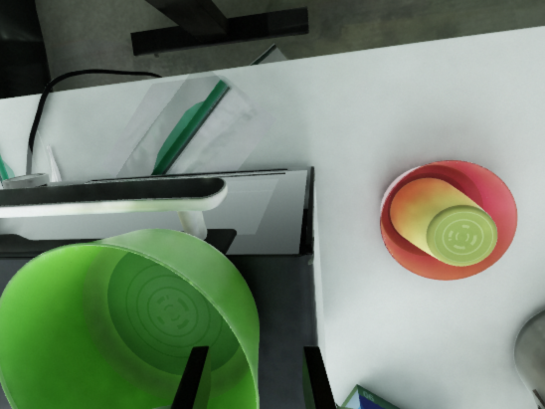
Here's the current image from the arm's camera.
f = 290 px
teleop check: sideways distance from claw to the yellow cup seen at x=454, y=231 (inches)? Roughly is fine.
Just about 6 inches to the right.
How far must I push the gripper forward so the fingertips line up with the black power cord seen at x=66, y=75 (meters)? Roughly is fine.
About 0.30 meters.
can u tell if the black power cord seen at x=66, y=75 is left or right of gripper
Left, I think.
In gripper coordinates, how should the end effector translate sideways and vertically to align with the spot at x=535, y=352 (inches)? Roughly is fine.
Shift 11 inches to the right and 5 inches down.
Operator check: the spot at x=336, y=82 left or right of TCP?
I'd say right.
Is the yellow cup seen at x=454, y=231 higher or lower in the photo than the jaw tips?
The yellow cup seen at x=454, y=231 is higher in the photo.
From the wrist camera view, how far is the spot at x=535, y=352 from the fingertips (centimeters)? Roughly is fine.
Estimated at 34 centimeters.
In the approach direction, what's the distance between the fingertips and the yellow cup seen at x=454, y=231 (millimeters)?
It's 120 millimeters.
